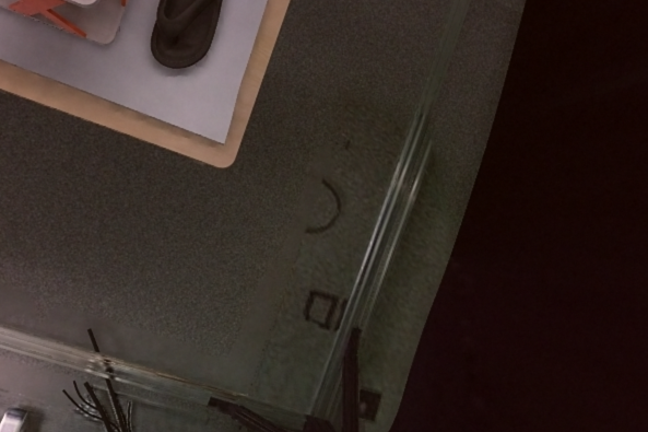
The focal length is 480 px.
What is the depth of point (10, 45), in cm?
90.1
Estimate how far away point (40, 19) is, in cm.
89.9
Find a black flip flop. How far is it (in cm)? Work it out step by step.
Location: (189, 39)
Endpoints: (156, 19), (215, 32)
Size in the image = √((215 - 156)² + (32 - 19)²) = 60 px
True size ≈ 11.7 cm
Distance = focal length · true size / size in the image = 480 · 11.7 / 60 = 93.6 cm
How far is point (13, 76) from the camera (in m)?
0.919
